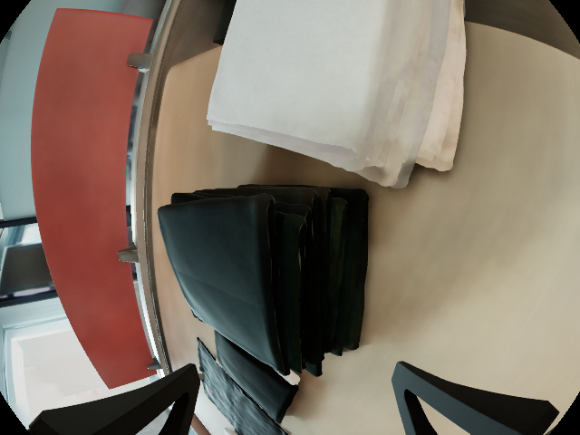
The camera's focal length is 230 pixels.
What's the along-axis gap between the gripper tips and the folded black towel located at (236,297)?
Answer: Estimated 8.1 centimetres.
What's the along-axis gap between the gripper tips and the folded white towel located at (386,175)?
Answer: Estimated 6.9 centimetres.
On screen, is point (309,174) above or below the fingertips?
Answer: Point (309,174) appears above the fingertips in the picture.
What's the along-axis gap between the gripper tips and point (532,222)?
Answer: Estimated 1.6 centimetres.
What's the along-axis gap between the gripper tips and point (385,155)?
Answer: Estimated 6.1 centimetres.
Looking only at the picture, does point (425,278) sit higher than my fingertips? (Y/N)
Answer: Y.
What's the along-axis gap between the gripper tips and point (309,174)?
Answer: Estimated 14.5 centimetres.
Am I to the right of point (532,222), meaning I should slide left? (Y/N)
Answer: N
